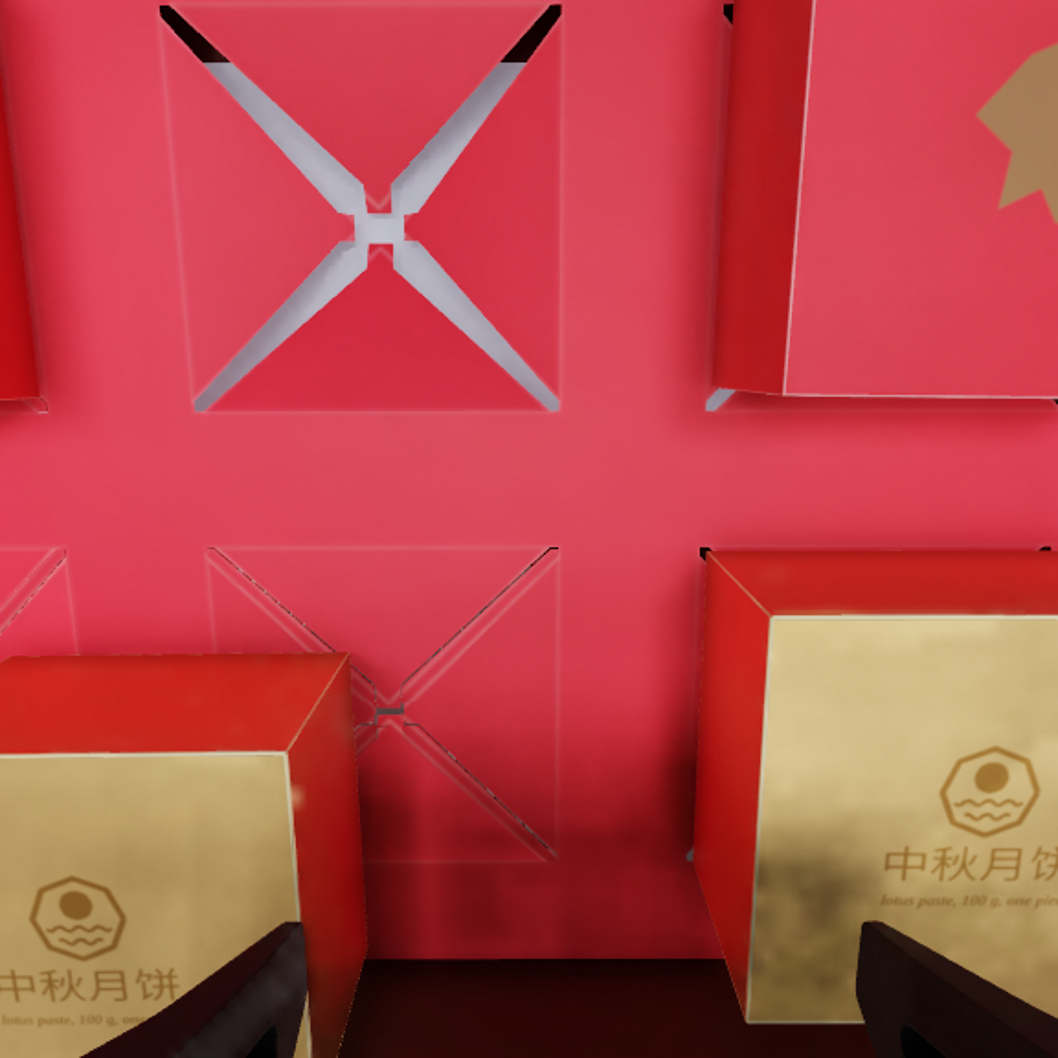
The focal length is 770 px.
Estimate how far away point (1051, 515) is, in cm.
17.6
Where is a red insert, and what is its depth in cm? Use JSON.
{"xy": [588, 175], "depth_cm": 16.2}
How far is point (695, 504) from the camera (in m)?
0.18
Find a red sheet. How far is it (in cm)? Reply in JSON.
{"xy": [438, 665], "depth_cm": 18.3}
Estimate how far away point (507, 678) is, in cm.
18.4
